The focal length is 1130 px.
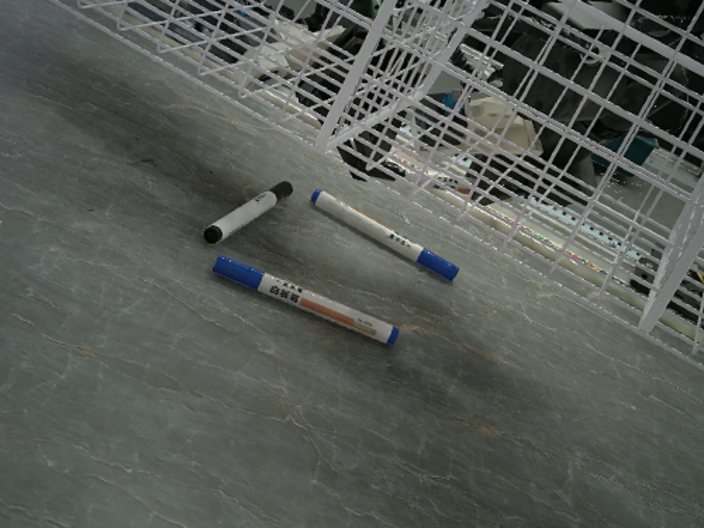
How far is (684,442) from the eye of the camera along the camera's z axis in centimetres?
86.4

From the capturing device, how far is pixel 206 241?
827 millimetres

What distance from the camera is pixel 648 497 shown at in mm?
772

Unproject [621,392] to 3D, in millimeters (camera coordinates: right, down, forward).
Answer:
(214, 102, 894)

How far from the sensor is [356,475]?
661 millimetres

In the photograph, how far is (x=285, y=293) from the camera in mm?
791

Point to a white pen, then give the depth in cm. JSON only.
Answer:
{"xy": [393, 237], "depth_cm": 93.9}

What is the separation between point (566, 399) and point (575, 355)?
7.8 cm

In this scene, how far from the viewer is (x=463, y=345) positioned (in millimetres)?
851

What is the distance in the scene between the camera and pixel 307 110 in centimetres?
37.0

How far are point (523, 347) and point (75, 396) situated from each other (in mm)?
393

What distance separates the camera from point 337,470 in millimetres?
657

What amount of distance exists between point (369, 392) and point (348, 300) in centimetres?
11.2

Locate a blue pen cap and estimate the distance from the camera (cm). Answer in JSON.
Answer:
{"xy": [240, 271], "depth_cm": 78.7}

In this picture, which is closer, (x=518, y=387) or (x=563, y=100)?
(x=563, y=100)

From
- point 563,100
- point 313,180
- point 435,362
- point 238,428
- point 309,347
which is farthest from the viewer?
point 313,180

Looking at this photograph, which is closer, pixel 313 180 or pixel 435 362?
pixel 435 362

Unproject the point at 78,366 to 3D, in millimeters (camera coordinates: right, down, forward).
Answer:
(-154, 58, 643)

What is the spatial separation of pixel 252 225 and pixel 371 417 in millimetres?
223
